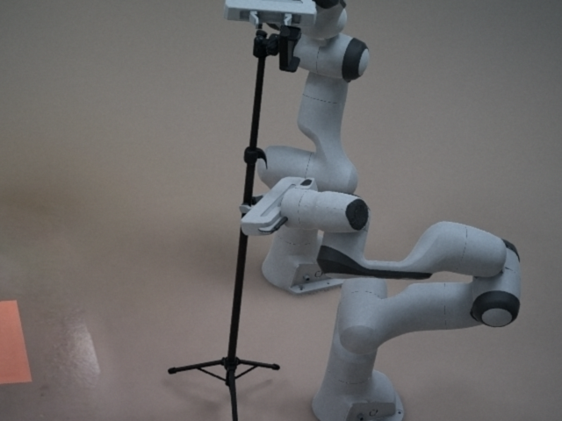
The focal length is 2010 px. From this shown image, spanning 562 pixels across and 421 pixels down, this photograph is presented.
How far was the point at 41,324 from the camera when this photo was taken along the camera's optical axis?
4.99m

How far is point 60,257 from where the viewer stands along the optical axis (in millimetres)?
5194

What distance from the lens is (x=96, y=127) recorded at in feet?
18.47

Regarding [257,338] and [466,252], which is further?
[257,338]

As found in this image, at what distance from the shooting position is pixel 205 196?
546.1 centimetres

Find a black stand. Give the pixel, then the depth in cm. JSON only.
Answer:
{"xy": [286, 32], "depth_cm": 416.5}

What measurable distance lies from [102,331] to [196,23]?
139.8 centimetres

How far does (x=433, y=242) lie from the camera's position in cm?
444.3

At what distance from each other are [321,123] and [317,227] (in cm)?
65.6

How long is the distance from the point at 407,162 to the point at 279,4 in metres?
1.41

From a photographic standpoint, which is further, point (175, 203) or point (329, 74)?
point (175, 203)

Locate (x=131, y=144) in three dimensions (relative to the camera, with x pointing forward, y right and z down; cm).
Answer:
(559.3, -41.6, -18.4)

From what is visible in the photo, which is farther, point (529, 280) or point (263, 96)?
point (263, 96)

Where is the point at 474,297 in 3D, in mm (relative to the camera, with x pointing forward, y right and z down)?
(4547, 438, 198)

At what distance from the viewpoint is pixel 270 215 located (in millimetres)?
4388

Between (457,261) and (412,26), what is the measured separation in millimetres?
1899

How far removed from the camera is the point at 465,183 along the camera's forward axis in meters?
5.66

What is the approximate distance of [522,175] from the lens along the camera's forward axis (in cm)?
572.1
